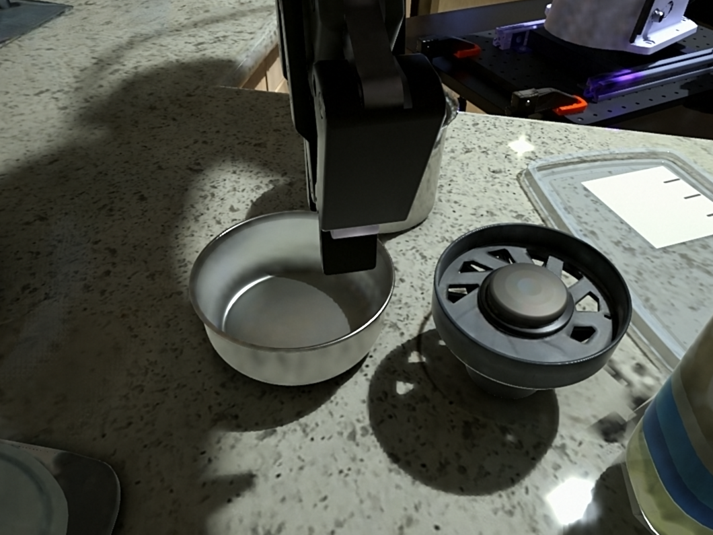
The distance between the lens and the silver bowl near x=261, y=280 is 35.4cm.
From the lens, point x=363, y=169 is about 13.8cm away.
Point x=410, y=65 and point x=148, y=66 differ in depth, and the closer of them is point x=410, y=65.
